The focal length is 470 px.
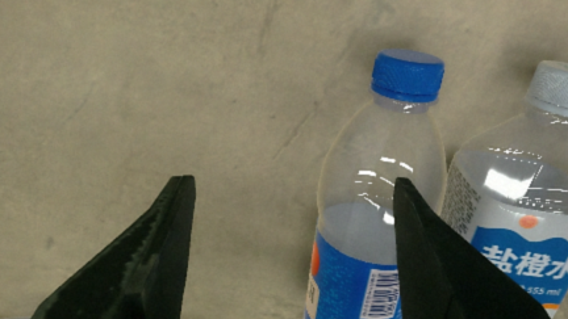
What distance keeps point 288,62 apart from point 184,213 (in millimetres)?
106

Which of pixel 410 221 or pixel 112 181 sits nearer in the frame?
pixel 410 221

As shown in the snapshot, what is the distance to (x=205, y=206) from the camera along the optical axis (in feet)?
0.914

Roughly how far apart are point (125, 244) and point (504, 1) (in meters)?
0.204

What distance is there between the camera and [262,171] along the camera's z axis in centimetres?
26.9

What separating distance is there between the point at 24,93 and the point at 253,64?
121mm

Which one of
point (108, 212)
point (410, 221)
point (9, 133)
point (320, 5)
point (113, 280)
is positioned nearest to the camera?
point (113, 280)

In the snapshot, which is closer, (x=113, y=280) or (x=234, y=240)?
(x=113, y=280)

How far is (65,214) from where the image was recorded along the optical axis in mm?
280

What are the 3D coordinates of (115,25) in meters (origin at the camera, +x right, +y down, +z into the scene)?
(-0.082, -0.065, 0.234)

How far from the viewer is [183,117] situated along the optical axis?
25.5 cm

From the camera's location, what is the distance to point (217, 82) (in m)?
0.246

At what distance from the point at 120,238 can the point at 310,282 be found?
0.136 m

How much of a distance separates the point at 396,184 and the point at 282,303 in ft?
0.532

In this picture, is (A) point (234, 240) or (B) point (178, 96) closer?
(B) point (178, 96)

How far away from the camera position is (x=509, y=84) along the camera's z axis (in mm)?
248

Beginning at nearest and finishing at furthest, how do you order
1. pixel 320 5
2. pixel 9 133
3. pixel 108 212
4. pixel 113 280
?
pixel 113 280 < pixel 320 5 < pixel 9 133 < pixel 108 212

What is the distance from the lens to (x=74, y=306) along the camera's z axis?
0.121m

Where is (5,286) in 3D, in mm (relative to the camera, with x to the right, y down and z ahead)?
(-180, 82, 304)

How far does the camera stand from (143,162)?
10.47 inches

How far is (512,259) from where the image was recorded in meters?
0.219

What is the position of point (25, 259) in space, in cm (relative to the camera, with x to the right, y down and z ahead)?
(-16.1, 6.3, 29.4)

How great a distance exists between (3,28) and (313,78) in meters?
0.154
